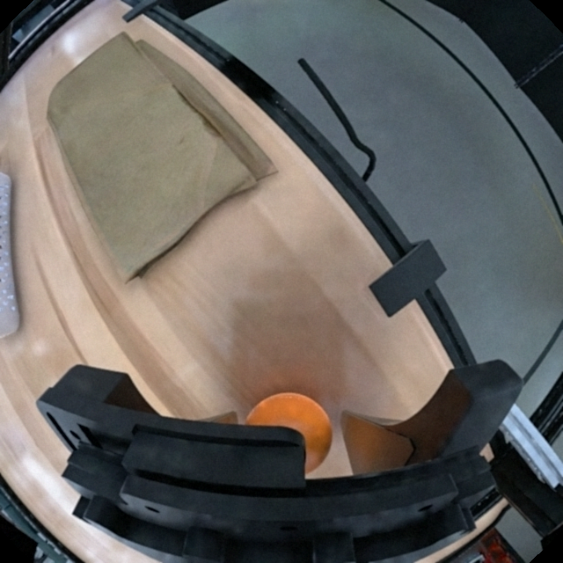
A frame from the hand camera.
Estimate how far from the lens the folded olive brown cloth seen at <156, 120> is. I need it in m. 0.146 meters
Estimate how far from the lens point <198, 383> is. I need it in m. 0.159 meters
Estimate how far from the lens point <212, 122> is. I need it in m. 0.152 meters
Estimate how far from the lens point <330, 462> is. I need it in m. 0.159 meters
